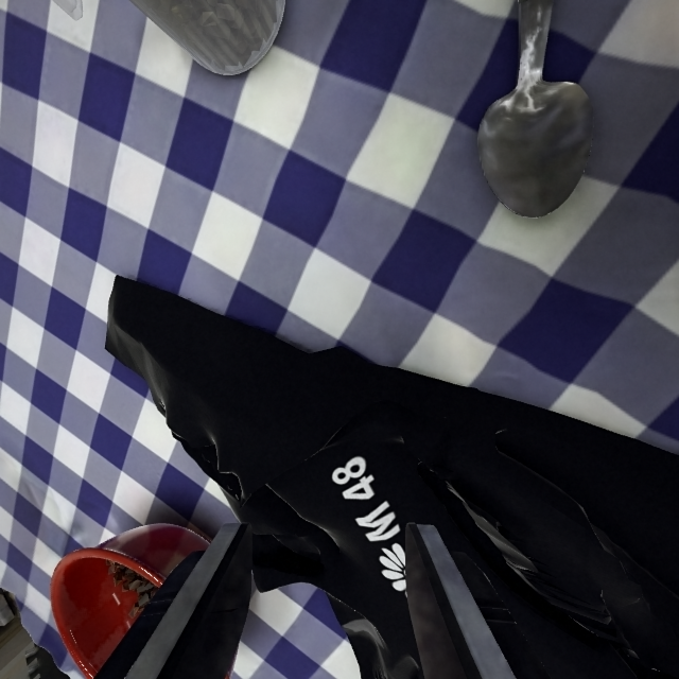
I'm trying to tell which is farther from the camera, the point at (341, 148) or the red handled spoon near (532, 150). Depth comparison of the point at (341, 148) and the red handled spoon near (532, 150): the farther is the point at (341, 148).
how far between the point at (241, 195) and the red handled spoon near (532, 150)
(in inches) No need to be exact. The point at (241, 195) and the red handled spoon near (532, 150) are 6 inches apart.
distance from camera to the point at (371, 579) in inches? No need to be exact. The distance from the camera to the point at (371, 579) comes out to 6 inches.
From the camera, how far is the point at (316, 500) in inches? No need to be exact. The estimated depth of the point at (316, 500) from the camera is 6 inches.
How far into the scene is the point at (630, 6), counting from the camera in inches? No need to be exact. The distance from the camera to the point at (630, 6) comes out to 4 inches.
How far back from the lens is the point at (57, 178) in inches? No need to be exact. The camera sees the point at (57, 178) at a depth of 8 inches.
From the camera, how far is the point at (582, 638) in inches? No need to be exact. Looking through the camera, the point at (582, 638) is about 5 inches away.
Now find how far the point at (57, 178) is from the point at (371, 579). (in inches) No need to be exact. The point at (371, 579) and the point at (57, 178) are 14 inches apart.
